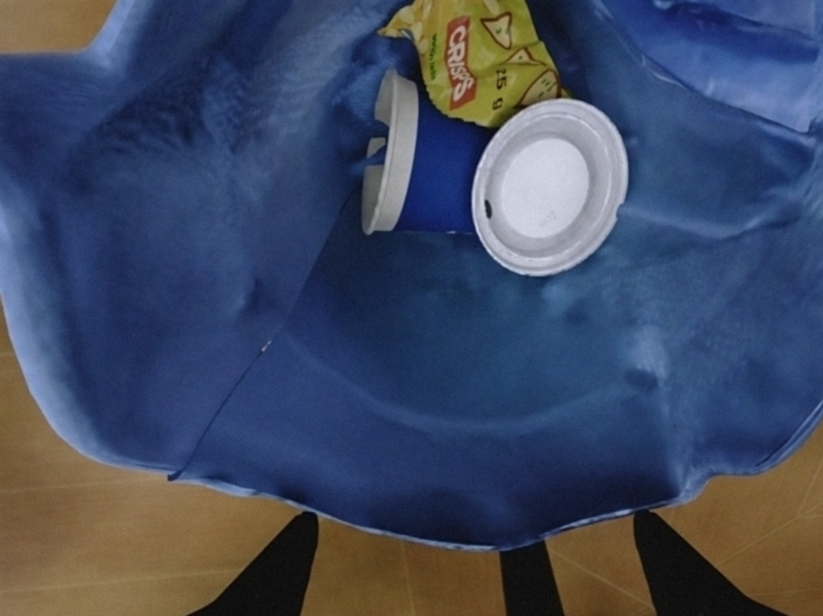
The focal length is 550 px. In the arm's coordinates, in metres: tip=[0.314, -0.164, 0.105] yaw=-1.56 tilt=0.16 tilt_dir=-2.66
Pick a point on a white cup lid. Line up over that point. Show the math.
White cup lid: pixel (556, 208)
Spot straight below the gripper: (440, 202)
Offset right in the picture ≈ 0.065 m
Offset up in the picture ≈ -0.008 m
Picture right, in the arm's axes = (cos(yaw), sin(yaw)) = (cos(-1.56), sin(-1.56)) = (0.011, -1.000)
Picture up, in the arm's axes = (-sin(yaw), cos(yaw)) = (1.000, 0.011)
Move = offset right · picture right + offset up · picture up = 0.065 · (0.011, -1.000) + (-0.008) · (1.000, 0.011) = (-0.007, -0.065) m
New position = tip + move = (0.314, -0.164) + (-0.007, -0.065) = (0.307, -0.229) m
Length of the move = √((-0.007)² + (-0.065)²) = 0.065 m
Lined up before moving (within 0.02 m)? 0.065 ≥ 0.02, so no
